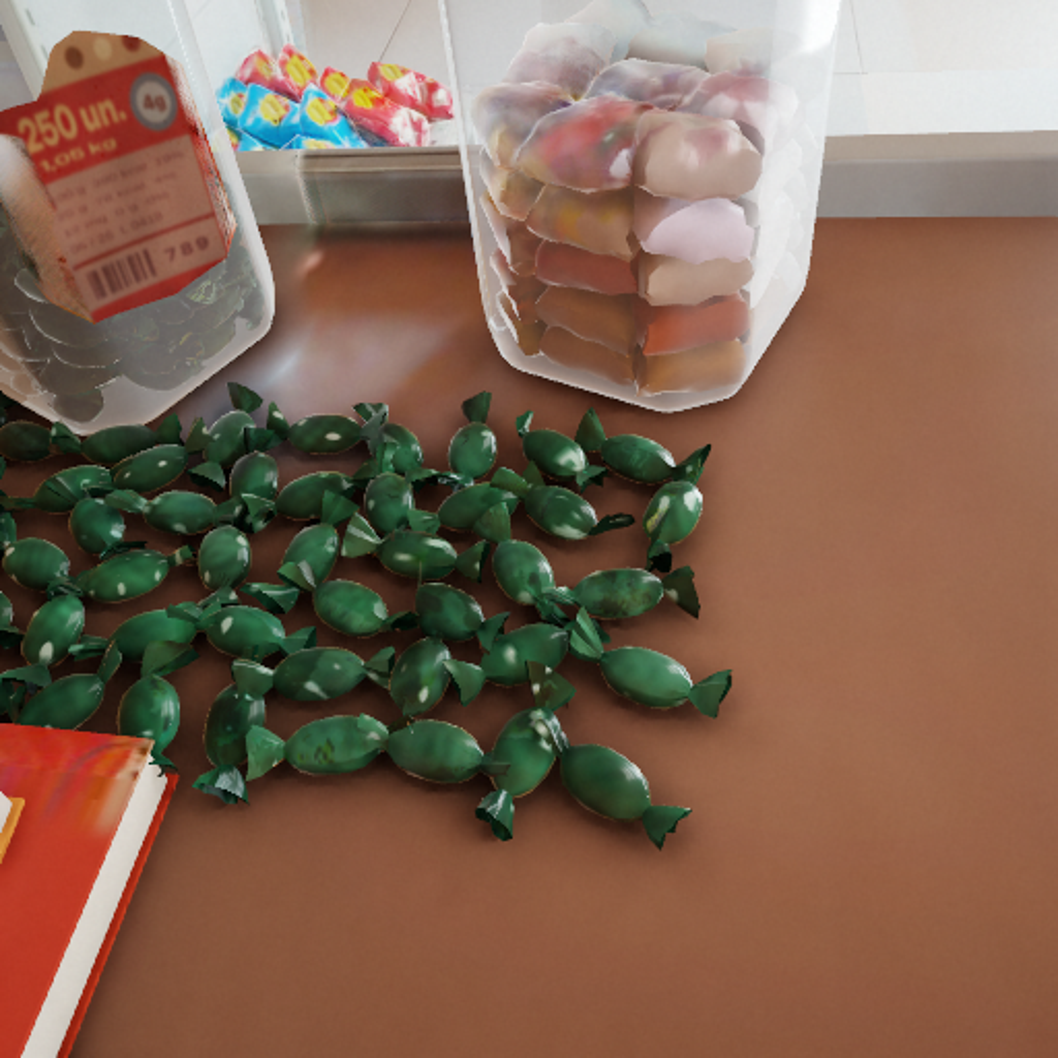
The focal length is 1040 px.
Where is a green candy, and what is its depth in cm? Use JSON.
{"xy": [108, 585], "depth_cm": 33.6}
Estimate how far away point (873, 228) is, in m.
0.449
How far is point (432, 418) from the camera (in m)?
0.392
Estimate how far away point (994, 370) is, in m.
0.381
